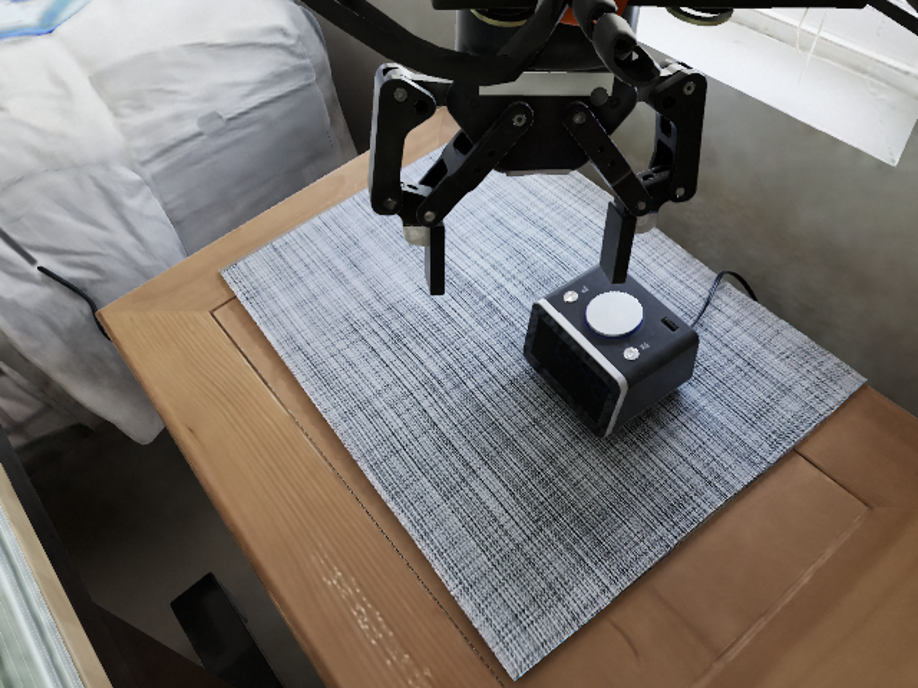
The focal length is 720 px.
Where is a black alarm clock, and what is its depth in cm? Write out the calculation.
Position in the image: (583, 357)
Edges: (557, 288), (660, 399)
Size in pixels = sqrt((660 - 557)**2 + (399 - 288)**2) = 151 px
Physical size ~ 10.9 cm
Distance from the camera = focal length * physical size / size in pixels = 720 * 10.9 / 151 = 52.0 cm
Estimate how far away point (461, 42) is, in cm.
28.9
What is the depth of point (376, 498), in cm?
52.4
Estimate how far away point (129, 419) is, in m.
0.950
